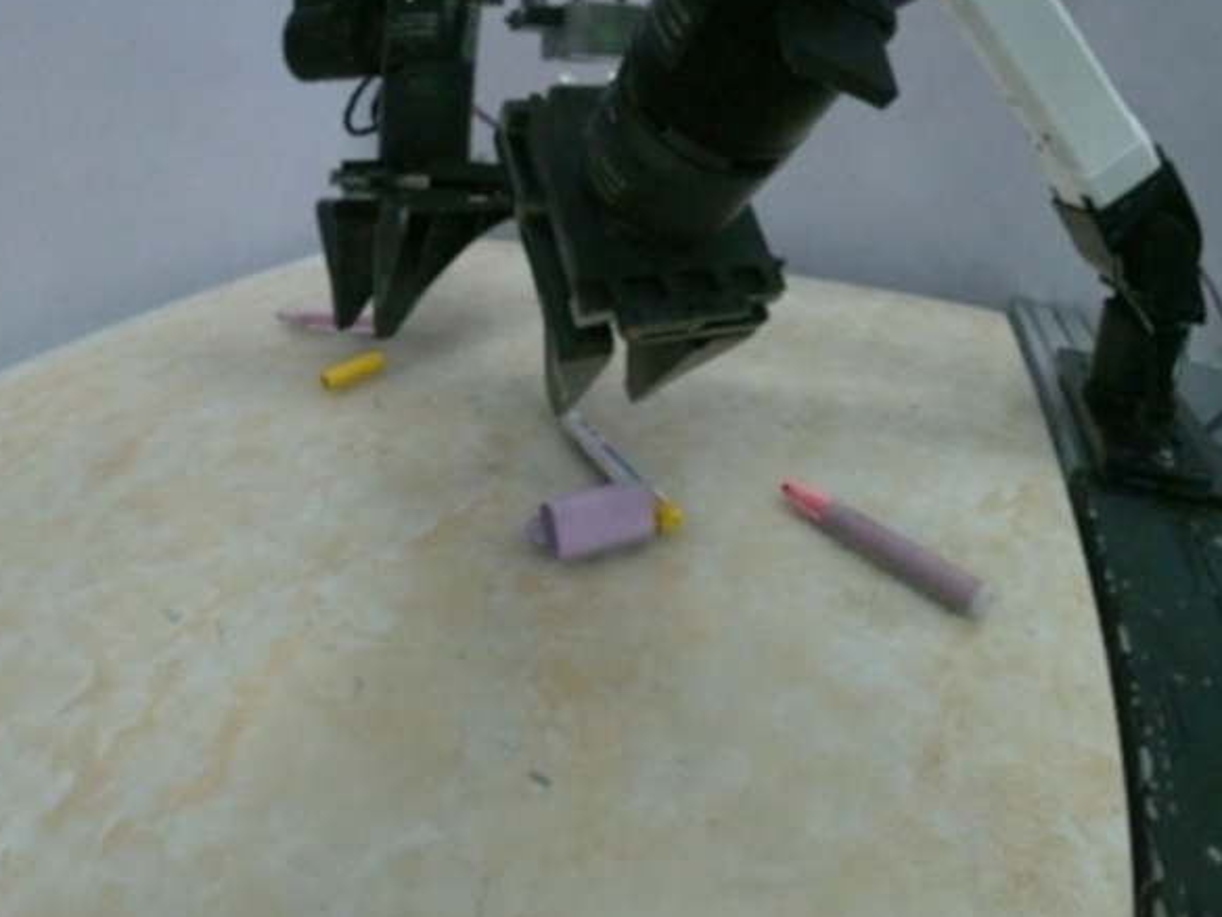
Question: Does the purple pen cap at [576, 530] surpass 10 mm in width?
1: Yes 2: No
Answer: 1

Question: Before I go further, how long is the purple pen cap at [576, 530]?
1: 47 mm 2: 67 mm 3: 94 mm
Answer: 1

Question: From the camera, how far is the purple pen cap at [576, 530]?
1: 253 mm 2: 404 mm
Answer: 1

